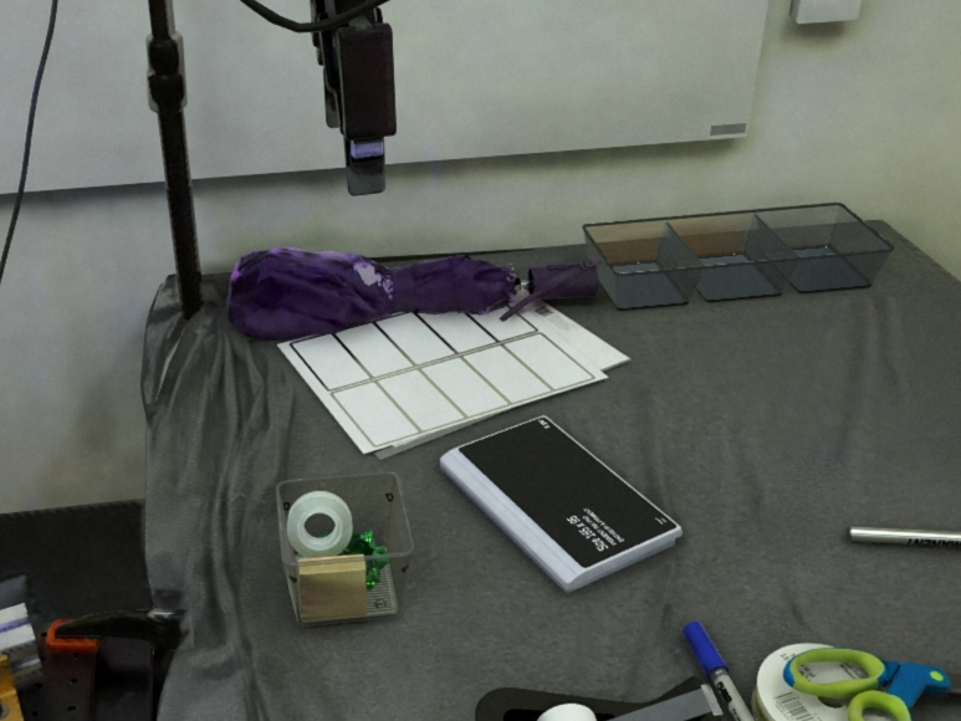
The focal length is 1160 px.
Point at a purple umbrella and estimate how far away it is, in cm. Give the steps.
Pixel: (297, 308)
Endpoints: (227, 298), (596, 268)
Span in the image = sqrt((596 - 227)**2 + (298 - 268)**2) = 370 px
Actual span ~ 41.3 cm
Distance = focal length * actual span / span in the image = 1160 * 41.3 / 370 = 129.5 cm
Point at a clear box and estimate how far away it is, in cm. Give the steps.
Pixel: (382, 588)
Endpoints: (340, 476), (354, 621)
Span in the image = sqrt((354 - 340)**2 + (621 - 476)**2) = 146 px
Actual span ~ 11.6 cm
Distance = focal length * actual span / span in the image = 1160 * 11.6 / 146 = 92.2 cm
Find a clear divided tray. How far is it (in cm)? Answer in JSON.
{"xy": [751, 254], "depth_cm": 140.0}
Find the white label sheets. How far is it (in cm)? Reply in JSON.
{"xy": [504, 369], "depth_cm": 120.7}
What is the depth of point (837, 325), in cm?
127.8
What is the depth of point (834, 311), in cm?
130.3
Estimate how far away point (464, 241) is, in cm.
143.2
